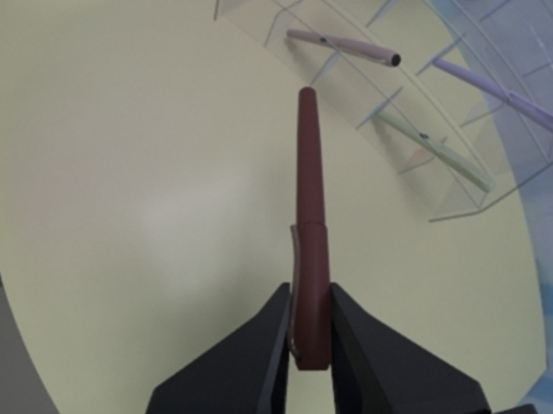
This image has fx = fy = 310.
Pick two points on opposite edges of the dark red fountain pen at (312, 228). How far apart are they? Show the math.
True size ~ 1.5 cm
Opposite edges: (290, 228), (327, 228)
Apparent size = 327 - 290 = 37 px
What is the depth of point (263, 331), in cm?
7.2
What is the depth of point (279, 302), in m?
0.09
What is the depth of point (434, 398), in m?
0.04
